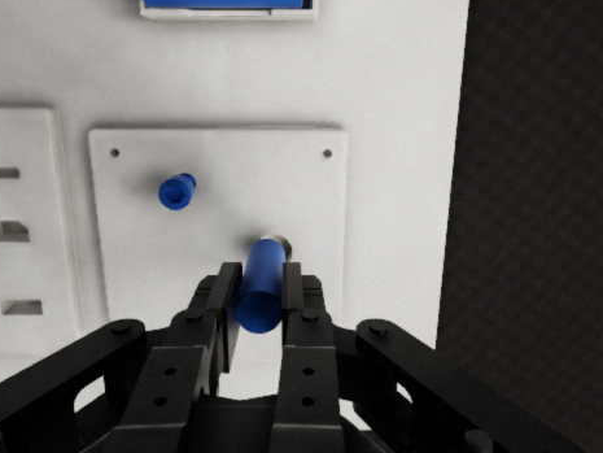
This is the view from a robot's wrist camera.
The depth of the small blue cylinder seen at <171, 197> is 7 inches.
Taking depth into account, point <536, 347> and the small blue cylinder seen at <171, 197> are 8 inches apart.
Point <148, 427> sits 3 inches from the camera.
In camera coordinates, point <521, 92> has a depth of 8 inches.
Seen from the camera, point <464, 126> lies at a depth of 8 inches.
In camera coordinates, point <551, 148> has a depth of 8 inches.
